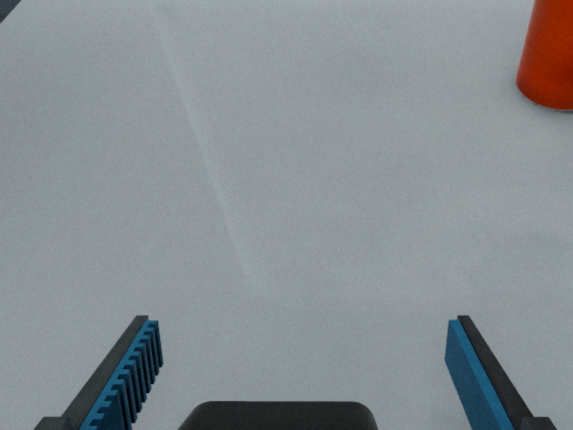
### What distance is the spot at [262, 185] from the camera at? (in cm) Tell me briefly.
28.5 centimetres or so.

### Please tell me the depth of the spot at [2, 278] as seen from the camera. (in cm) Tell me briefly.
The camera is 25.3 centimetres from the spot at [2, 278].

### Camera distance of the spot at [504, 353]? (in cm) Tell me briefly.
Around 21.1 centimetres.

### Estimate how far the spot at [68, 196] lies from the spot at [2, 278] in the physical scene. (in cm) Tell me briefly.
Close to 5.7 centimetres.

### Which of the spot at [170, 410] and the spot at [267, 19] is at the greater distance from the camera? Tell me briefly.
The spot at [267, 19] is deeper.

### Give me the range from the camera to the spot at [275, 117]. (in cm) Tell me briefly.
It's about 32.5 centimetres away.

